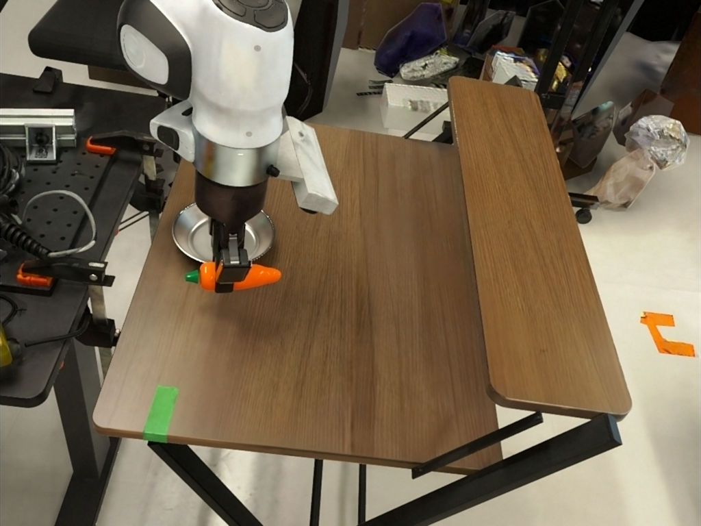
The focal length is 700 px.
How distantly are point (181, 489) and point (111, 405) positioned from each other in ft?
2.445

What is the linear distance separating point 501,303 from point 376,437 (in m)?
0.203

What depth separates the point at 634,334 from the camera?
1958mm

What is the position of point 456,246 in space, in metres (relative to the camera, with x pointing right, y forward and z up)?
(0.156, 1.035, 0.025)

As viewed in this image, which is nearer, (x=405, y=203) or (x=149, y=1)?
(x=149, y=1)

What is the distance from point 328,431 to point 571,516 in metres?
0.972

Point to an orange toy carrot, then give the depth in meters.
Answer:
(206, 280), 0.821 meters

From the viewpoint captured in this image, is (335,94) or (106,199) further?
(335,94)

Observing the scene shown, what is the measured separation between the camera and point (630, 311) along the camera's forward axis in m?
2.022

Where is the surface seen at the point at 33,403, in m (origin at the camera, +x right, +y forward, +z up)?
(-0.335, 0.743, -0.148)

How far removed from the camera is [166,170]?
215.1cm

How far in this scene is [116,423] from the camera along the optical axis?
744mm

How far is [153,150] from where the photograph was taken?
1.015m

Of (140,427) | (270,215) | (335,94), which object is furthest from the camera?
(335,94)

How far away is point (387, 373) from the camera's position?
847 millimetres

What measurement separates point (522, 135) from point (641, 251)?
1.376m

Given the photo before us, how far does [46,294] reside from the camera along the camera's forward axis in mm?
831

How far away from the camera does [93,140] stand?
3.317 ft
